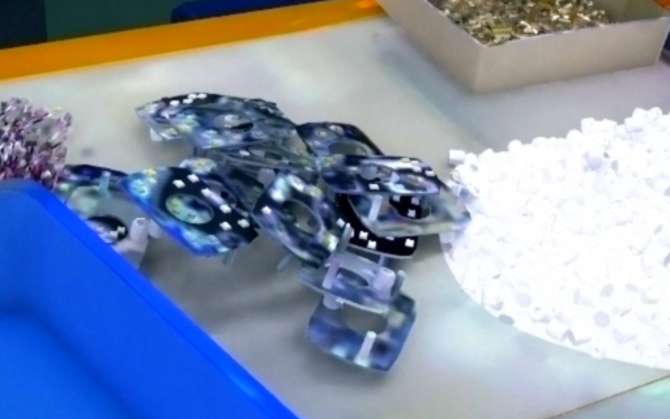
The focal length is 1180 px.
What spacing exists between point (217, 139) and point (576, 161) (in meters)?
0.186

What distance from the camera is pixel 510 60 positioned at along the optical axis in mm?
711

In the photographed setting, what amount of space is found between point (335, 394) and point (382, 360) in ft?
0.081

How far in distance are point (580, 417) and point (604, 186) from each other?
0.131m

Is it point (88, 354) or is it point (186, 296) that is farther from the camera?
point (186, 296)

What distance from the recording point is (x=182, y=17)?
142.6 centimetres

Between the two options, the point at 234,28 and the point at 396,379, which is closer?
the point at 396,379

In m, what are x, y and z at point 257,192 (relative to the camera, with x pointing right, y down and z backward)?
(-0.036, -0.008, -0.558)

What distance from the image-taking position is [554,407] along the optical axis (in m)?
0.504

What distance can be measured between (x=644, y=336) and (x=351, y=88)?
26.1 centimetres

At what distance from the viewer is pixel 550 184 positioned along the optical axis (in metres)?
0.615

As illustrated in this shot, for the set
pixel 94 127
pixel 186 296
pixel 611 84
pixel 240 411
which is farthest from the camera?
pixel 611 84

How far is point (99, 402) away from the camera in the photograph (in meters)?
0.483

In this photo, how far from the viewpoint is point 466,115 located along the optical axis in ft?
2.292

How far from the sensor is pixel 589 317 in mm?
545

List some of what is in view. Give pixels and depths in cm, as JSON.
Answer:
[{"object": "beige tray", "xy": [524, 60], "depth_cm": 71.7}]

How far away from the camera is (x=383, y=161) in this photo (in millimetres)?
599

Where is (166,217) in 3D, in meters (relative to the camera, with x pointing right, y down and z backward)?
(-0.073, 0.003, -0.512)
